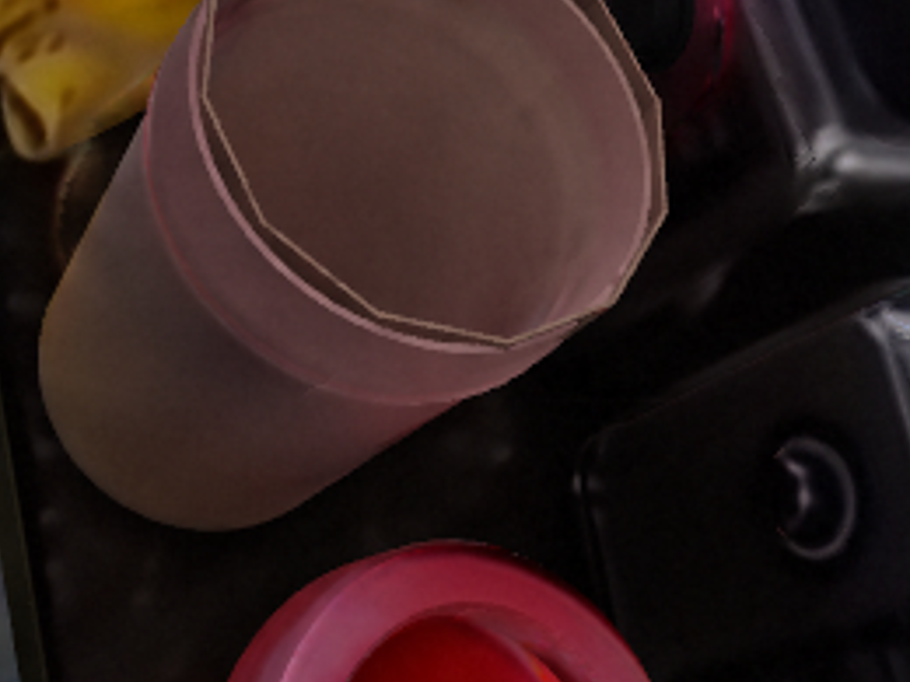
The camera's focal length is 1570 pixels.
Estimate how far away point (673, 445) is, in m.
0.641
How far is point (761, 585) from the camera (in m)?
0.587
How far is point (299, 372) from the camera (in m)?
0.458
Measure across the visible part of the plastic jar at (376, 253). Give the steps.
Actual size ≈ 13.6 cm
Edges: (147, 101), (535, 359)
Size in the image = √((535 − 147)² + (359 − 101)²) = 466 px
